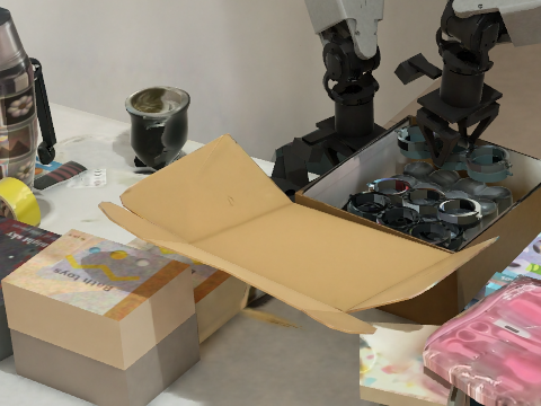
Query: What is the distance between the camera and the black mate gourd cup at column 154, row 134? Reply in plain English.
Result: 3.29m.
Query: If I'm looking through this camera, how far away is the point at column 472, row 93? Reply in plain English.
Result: Looks like 2.95m.
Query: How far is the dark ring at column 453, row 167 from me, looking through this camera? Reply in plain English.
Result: Approximately 3.02m.
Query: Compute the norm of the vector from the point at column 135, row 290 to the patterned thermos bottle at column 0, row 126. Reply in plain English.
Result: approx 0.48m
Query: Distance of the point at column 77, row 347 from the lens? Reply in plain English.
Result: It's 2.80m away.
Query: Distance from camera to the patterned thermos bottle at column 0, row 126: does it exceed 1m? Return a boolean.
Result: true
